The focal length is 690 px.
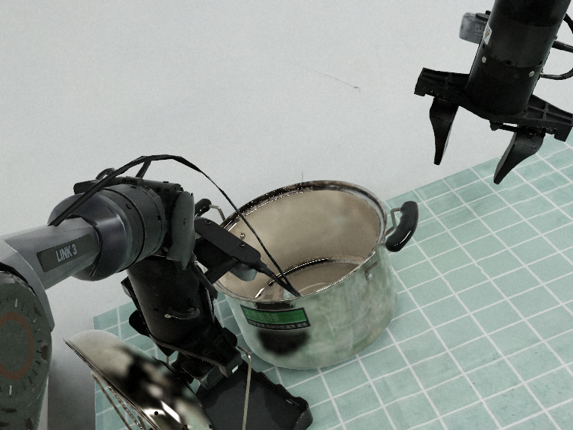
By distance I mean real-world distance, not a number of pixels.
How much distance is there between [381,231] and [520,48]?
0.283 meters

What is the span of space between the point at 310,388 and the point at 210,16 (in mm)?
462

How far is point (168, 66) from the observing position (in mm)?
869

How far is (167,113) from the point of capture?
90.0cm

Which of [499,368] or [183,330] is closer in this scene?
[183,330]

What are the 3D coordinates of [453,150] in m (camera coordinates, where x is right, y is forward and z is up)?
(0.251, 1.037, 0.097)

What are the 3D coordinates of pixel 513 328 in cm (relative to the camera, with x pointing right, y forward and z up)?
(25.6, 77.9, -12.7)

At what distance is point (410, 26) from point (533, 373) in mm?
471

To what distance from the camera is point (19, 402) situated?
0.916 feet

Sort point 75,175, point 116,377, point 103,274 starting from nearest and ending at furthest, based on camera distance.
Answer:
point 103,274
point 116,377
point 75,175

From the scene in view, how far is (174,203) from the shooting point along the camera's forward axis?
1.686ft

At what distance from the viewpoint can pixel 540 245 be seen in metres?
0.875

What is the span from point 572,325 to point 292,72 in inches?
18.15

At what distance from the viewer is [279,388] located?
785mm

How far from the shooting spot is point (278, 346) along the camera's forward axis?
0.794m

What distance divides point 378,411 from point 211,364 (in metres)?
0.212

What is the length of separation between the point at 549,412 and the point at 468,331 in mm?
138

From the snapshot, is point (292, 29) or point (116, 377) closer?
point (116, 377)

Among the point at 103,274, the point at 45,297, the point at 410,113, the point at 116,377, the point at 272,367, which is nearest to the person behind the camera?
the point at 45,297

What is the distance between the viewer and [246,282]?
3.029 ft

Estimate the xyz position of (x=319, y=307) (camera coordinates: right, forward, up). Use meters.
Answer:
(0.036, 0.752, -0.101)

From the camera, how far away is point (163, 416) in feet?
1.931

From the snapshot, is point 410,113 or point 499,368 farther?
point 410,113
